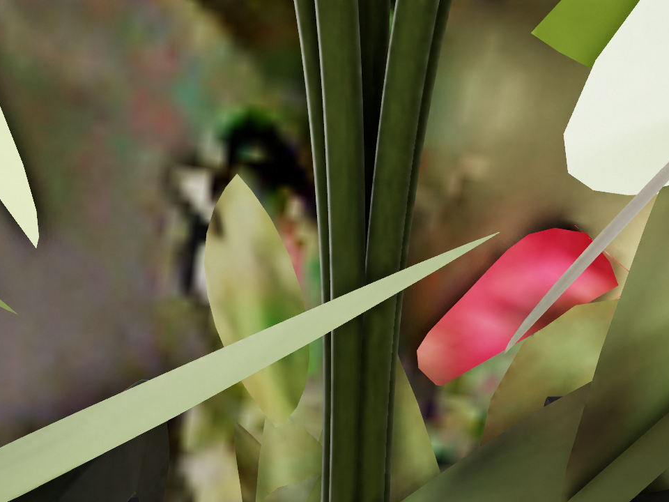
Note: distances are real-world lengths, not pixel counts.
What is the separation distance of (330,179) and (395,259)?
0.012m

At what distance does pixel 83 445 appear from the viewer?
0.201ft

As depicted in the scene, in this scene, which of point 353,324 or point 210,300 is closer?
point 353,324

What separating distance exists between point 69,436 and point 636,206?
0.048 metres

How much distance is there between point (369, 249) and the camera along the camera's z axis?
0.297 ft

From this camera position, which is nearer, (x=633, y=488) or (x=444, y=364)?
(x=633, y=488)

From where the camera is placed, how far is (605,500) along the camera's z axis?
73 millimetres

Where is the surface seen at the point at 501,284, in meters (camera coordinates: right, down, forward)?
(0.025, 0.005, 0.128)

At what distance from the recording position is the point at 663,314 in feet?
0.258

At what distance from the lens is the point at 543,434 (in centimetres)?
9.5

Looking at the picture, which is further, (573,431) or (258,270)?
(258,270)

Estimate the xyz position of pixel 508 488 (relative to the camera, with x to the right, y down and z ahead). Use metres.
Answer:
(0.018, 0.024, 0.088)

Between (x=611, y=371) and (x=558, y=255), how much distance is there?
0.052 metres

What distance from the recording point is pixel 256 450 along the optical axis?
0.136 m

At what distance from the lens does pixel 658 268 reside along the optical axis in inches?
3.06

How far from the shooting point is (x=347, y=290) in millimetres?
92

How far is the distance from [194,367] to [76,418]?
0.047 feet

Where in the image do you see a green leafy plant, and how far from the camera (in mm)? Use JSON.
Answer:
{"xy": [385, 133], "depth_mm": 83}
